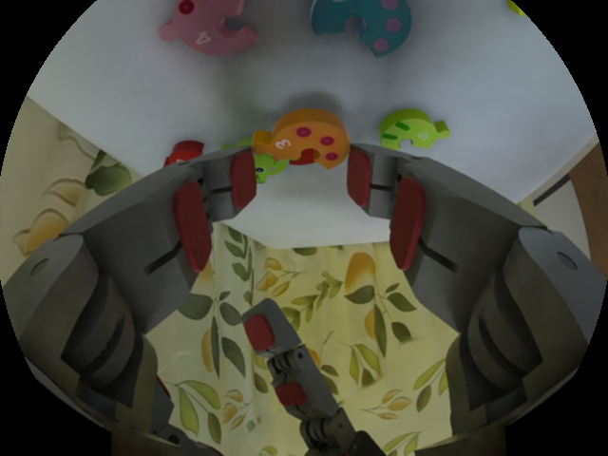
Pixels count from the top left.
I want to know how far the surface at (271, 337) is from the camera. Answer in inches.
~6.1 inches
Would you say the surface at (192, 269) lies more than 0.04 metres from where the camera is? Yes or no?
yes
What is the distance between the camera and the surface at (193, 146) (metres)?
~0.165 metres
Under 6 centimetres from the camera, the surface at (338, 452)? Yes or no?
no
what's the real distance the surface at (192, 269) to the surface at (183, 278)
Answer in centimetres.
~0.6 centimetres
